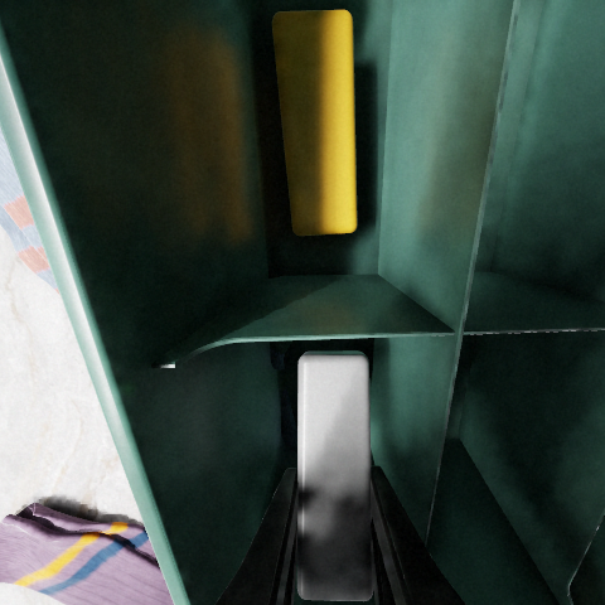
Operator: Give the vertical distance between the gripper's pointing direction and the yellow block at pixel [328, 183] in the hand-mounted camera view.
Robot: 10.1 cm up
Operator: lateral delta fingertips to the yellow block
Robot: 0.2 cm to the left
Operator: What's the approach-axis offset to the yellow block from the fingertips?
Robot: 3.3 cm
